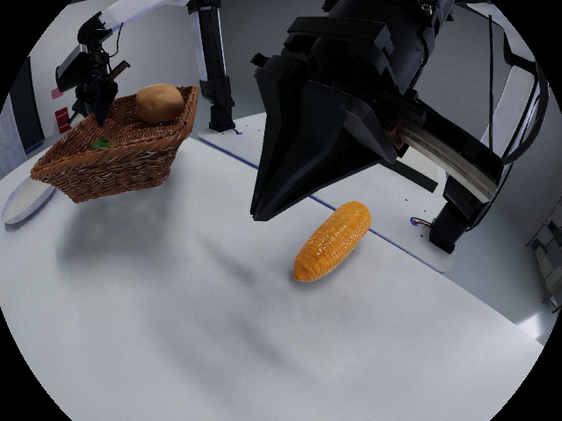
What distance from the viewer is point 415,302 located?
0.19 metres

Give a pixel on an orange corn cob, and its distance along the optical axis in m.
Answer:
[333, 233], 0.202 m

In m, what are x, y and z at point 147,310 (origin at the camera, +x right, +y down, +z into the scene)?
(-0.129, 0.097, 0.153)

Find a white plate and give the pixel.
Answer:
[51,189]

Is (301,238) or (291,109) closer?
(291,109)

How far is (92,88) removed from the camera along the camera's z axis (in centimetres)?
18.5

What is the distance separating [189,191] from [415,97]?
0.987 feet

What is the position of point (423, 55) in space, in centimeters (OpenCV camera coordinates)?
(7.1, -7.8, 6.3)

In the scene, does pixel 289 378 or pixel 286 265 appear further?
pixel 286 265

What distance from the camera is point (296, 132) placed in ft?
0.34

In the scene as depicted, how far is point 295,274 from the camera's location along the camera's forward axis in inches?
7.33

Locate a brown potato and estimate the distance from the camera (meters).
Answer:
(165, 95), 0.246 meters

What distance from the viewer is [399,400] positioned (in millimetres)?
108

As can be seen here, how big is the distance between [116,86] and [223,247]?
351 mm

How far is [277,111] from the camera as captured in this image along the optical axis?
9.3cm

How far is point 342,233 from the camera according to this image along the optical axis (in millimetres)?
203

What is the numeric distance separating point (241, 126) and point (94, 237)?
47.9 cm

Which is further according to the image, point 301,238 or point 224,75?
point 224,75

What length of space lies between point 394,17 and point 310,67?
48 millimetres

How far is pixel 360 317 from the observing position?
7.06 inches
